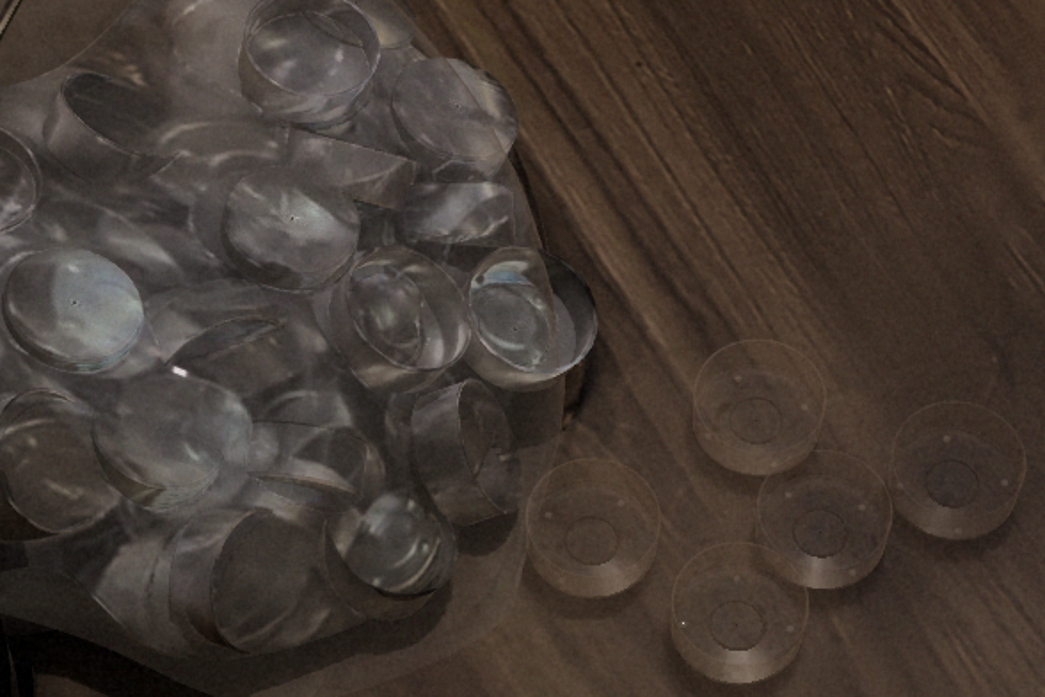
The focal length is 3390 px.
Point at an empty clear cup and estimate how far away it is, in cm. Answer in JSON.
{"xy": [935, 509], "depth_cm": 93.8}
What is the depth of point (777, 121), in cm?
100.8
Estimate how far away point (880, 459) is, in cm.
95.0
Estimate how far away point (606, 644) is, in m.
0.923
